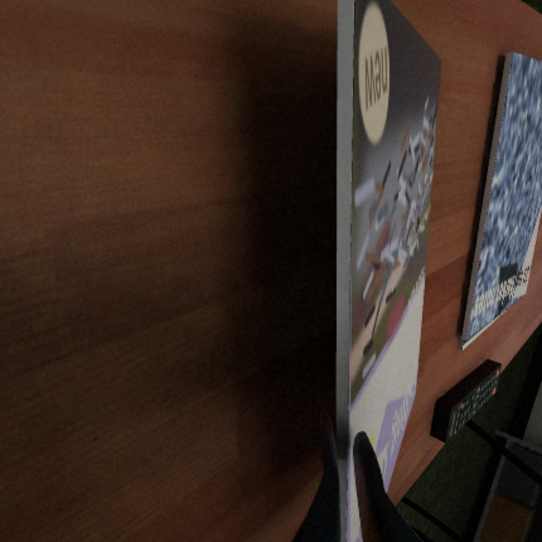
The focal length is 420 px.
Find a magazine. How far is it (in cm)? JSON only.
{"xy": [535, 127], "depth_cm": 44.1}
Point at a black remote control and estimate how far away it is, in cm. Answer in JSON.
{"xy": [468, 398], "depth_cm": 45.1}
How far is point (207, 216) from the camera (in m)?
0.169
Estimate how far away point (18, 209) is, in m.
0.120
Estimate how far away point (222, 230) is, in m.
0.177
